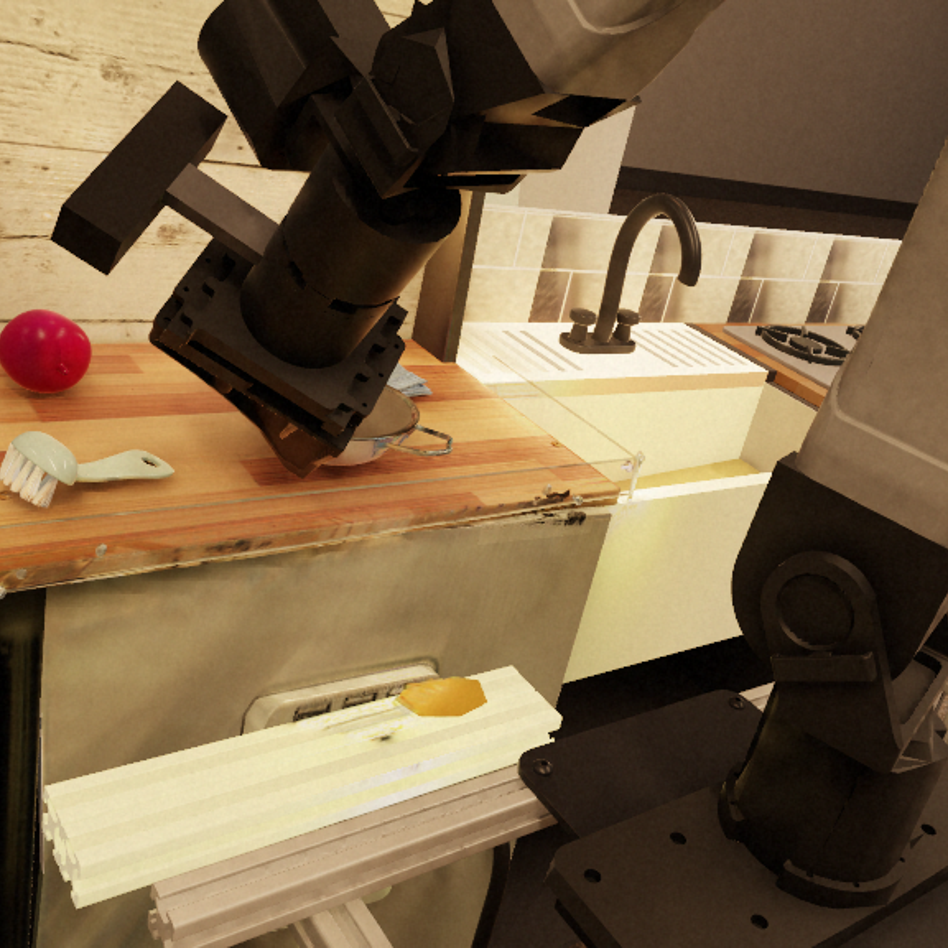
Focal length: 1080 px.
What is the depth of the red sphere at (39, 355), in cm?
57.2
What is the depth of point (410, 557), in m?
0.592
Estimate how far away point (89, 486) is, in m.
0.527
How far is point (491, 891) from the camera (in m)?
0.733
